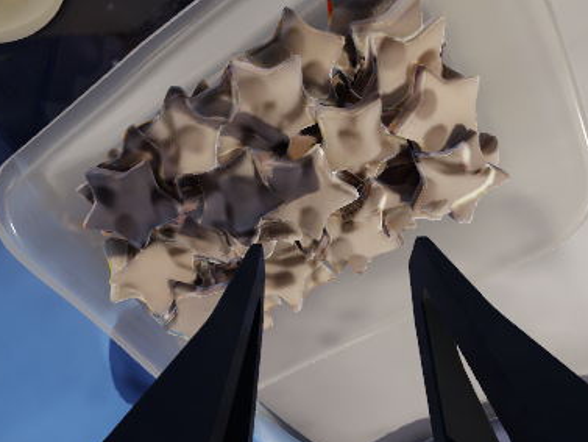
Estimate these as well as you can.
Depth ordering question: pixel (490, 292) in front of the star cookie at pixel (289, 181) relative to the camera?
No.
Which is more close to camera, pixel (203, 267) or pixel (97, 172)?
Pixel (97, 172).
Range to pixel (345, 375)?
0.238 meters.
Find the distance between pixel (114, 24) and the camera.
0.167 meters.
If I'm looking through this camera, how far away is pixel (301, 438)?
0.264 meters.
What depth would a depth sensor at the camera report for pixel (435, 381)?
0.104 meters.
